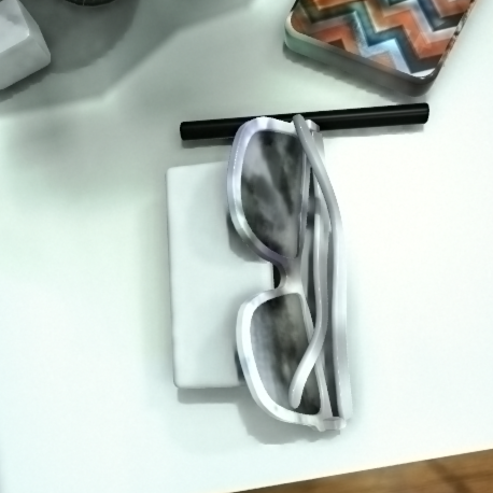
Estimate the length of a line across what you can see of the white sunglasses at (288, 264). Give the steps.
Real span ≈ 14.0 cm
Edges: (279, 120), (298, 424)
Apparent span = √((298 - 279)² + (424 - 120)²) = 305 px
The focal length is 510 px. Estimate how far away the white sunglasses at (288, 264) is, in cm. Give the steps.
Distance from the camera = focal length × real span / apparent span = 510 × 14.0 / 305 = 23.4 cm
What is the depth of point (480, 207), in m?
0.250
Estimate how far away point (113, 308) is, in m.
0.279
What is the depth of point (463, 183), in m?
0.252
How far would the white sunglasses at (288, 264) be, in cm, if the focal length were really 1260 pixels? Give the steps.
Distance from the camera = focal length × real span / apparent span = 1260 × 14.0 / 305 = 57.8 cm
